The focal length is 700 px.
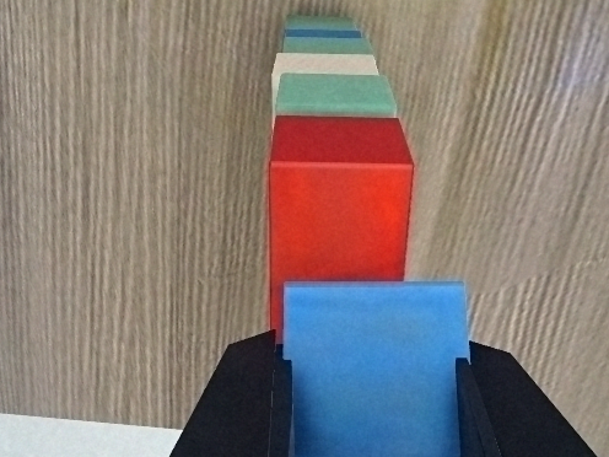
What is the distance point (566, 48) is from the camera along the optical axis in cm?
30.4

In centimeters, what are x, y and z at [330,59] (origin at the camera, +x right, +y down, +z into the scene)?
(0.8, -5.1, 20.9)

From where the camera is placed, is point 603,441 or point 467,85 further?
point 603,441

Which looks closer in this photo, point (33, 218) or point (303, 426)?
point (303, 426)

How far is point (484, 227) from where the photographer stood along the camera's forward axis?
1.132 feet

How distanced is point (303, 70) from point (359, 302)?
0.336 feet

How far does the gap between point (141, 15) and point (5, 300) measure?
168mm

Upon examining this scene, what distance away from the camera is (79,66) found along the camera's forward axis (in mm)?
310

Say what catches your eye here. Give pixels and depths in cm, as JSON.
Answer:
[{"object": "blue triangular block", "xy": [351, 355], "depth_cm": 10.9}, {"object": "green arch block", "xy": [337, 86], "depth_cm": 17.8}]

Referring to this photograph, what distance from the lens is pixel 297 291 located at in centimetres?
11.2

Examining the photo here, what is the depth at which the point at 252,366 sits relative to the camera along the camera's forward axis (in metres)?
0.11

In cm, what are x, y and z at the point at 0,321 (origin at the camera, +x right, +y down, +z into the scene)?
(-15.9, 4.9, 37.2)

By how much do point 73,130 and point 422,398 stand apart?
0.853ft

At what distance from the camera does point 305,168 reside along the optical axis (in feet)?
0.46

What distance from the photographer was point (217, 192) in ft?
1.11

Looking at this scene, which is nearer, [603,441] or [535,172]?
[535,172]

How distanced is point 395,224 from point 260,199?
0.651ft

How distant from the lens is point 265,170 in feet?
1.09
